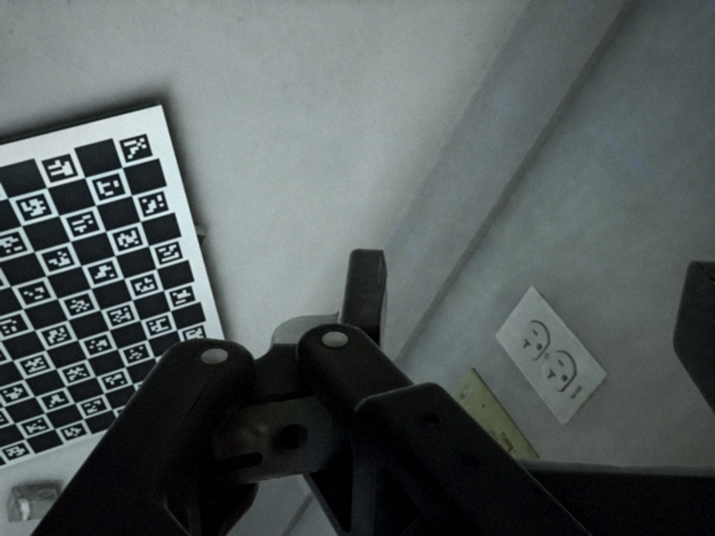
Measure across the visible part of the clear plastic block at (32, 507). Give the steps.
Real size ≈ 4.1 cm
Edge pixels: (30, 485), (34, 519)
Apparent size = √((34 - 30)² + (519 - 485)²) = 34 px
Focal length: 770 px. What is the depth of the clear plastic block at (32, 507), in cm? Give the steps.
Depth = focal length × real size / apparent size = 770 × 4.1 / 34 = 92.9 cm
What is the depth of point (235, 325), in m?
0.849
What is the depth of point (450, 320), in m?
0.800
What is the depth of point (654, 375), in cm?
61.3
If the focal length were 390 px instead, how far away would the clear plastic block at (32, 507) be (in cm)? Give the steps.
Depth = focal length × real size / apparent size = 390 × 4.1 / 34 = 47.0 cm
